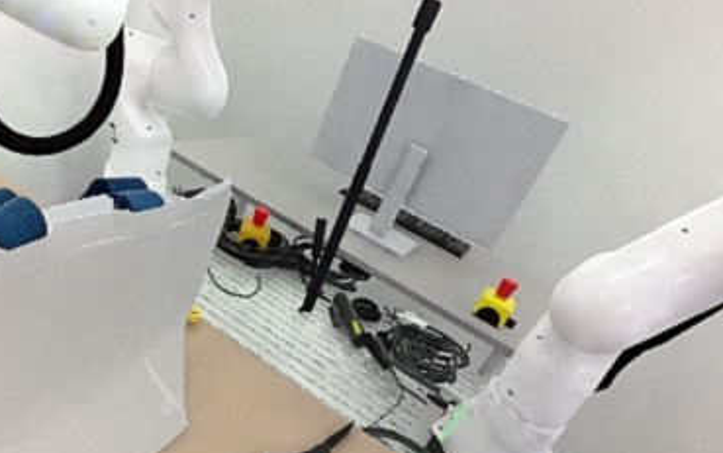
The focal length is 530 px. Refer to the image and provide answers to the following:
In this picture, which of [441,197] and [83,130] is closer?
[83,130]

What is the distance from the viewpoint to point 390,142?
1.42m

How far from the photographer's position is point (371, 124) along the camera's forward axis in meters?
1.43

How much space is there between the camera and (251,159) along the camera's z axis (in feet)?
5.40

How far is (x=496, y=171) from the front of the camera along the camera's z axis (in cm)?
133.7

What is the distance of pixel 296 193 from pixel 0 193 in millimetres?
1221

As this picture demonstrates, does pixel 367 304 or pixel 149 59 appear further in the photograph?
pixel 367 304

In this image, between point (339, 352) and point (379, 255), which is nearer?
point (339, 352)

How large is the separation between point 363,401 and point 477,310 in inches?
16.62

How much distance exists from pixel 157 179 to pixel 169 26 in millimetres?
280

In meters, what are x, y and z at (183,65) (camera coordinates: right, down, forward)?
(-0.310, -0.275, 0.903)

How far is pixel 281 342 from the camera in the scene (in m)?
0.98

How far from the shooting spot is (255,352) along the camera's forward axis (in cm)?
92.0

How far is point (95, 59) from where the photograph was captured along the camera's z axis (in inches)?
35.41

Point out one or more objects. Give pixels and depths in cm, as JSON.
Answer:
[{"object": "dark grey cylindrical handle", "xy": [351, 330], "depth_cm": 107.9}, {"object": "computer keyboard", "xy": [428, 228], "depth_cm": 167.7}, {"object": "desk monitor", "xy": [465, 159], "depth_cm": 135.8}]

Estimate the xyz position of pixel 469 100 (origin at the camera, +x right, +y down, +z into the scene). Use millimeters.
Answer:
(238, -285, 1335)

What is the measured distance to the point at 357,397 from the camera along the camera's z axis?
0.93 meters

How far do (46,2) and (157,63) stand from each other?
44.7 cm
